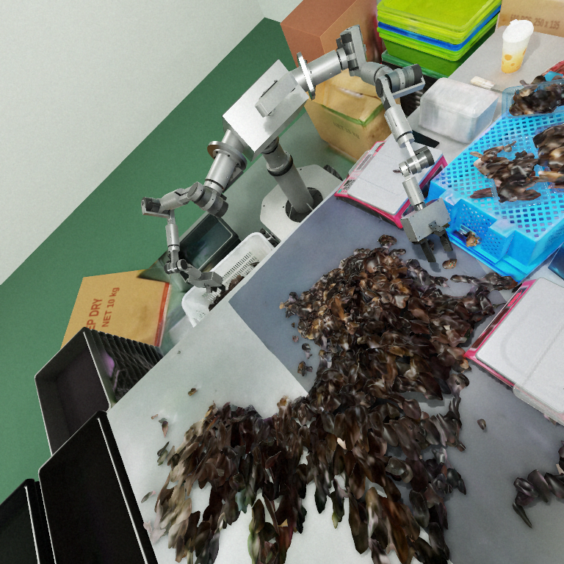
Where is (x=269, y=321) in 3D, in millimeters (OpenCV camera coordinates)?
(-53, 161, 1324)

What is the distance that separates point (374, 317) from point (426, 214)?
1.196 ft

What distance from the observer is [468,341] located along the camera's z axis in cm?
101.6

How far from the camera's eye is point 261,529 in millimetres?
1032

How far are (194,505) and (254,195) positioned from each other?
2145mm

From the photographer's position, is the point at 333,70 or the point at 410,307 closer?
the point at 410,307

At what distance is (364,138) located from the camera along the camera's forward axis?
203.0 centimetres

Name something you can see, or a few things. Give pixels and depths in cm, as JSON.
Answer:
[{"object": "upturned blue crate", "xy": [532, 254], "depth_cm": 95.0}, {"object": "drink cup", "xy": [509, 59], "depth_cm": 125.3}]

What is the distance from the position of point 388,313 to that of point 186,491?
37.71 inches

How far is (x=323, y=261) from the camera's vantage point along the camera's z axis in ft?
4.347

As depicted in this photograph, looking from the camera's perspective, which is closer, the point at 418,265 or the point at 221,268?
the point at 418,265

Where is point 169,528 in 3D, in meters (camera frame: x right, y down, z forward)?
(-0.405, 0.885, 1.163)

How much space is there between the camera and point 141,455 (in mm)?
1330

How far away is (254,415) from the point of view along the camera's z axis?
119.1cm

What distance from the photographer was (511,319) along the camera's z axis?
0.902m

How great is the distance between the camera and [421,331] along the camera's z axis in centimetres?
101.4

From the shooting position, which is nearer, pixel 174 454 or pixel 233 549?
pixel 233 549

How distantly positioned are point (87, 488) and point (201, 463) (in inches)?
31.73
